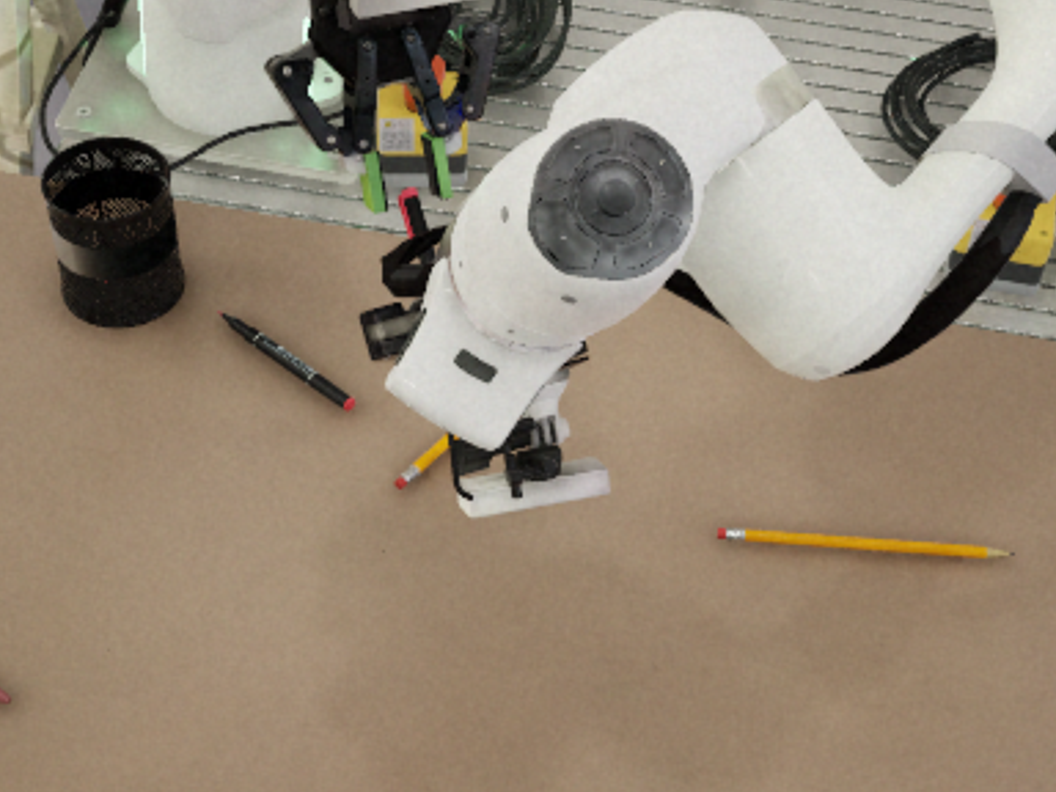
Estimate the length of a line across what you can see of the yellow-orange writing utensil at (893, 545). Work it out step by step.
Actual span ~ 18.3 cm
Edge pixels: (718, 533), (1014, 554)
Span in pixels = sqrt((1014 - 718)**2 + (554 - 533)**2) = 297 px
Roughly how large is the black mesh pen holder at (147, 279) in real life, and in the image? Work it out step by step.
Actual span ~ 12.6 cm
Edge pixels: (99, 137), (127, 326)
Span in pixels = sqrt((127 - 99)**2 + (326 - 137)**2) = 191 px
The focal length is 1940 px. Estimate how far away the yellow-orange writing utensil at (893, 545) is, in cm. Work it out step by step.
Distance = focal length * actual span / span in pixels = 1940 * 18.3 / 297 = 119.5 cm
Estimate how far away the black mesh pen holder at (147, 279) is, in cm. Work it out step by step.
Distance = focal length * actual span / span in pixels = 1940 * 12.6 / 191 = 128.0 cm
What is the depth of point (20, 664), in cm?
110.8
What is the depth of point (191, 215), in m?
1.38
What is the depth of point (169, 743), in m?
1.08
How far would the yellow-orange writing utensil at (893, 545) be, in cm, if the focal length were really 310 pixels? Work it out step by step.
Distance = focal length * actual span / span in pixels = 310 * 18.3 / 297 = 19.1 cm
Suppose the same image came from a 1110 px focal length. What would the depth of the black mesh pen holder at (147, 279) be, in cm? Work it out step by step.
Distance = focal length * actual span / span in pixels = 1110 * 12.6 / 191 = 73.2 cm
